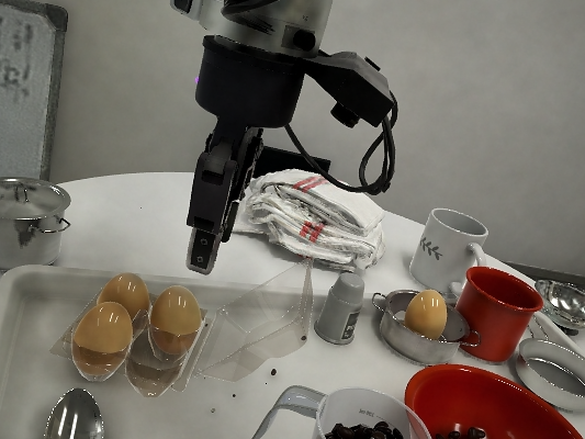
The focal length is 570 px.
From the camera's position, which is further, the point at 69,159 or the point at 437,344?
the point at 69,159

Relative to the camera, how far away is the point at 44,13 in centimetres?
103.8

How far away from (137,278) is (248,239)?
298 millimetres

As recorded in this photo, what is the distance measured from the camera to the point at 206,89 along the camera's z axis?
0.40 m

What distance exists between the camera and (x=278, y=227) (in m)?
0.77

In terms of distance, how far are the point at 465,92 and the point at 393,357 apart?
2.500 feet

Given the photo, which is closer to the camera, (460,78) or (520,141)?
(460,78)

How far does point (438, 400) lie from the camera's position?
52.6 centimetres

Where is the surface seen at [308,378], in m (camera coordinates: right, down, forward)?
(0.016, 0.153, 0.550)

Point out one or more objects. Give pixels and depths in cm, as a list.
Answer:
- egg carton (251, 327): 52.3 cm
- towel (346, 214): 78.1 cm
- white mug (448, 245): 76.6 cm
- red mug (486, 311): 63.6 cm
- small steel pot (395, 334): 62.1 cm

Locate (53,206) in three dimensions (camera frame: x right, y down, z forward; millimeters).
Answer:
(-250, -13, 592)

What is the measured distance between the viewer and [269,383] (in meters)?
0.53

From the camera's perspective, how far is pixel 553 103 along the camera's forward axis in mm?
1238

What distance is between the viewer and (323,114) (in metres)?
1.18

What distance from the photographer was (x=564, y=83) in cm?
122.1

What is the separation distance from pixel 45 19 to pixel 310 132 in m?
0.55

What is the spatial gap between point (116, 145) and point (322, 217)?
22.95 inches

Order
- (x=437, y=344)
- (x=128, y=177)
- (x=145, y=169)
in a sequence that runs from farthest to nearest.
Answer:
(x=145, y=169), (x=128, y=177), (x=437, y=344)
